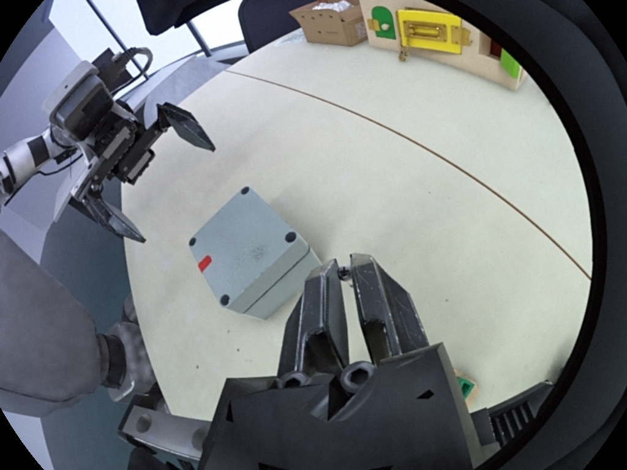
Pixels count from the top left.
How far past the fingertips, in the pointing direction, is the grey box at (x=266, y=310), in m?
0.047 m
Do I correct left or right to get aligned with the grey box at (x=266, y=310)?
left
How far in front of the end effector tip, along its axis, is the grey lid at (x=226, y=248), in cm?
5.6 cm
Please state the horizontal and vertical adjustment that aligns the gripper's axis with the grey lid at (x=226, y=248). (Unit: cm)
8.2 cm to the left / 2.8 cm down
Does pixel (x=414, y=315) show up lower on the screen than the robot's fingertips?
yes
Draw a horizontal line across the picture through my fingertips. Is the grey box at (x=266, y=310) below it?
yes
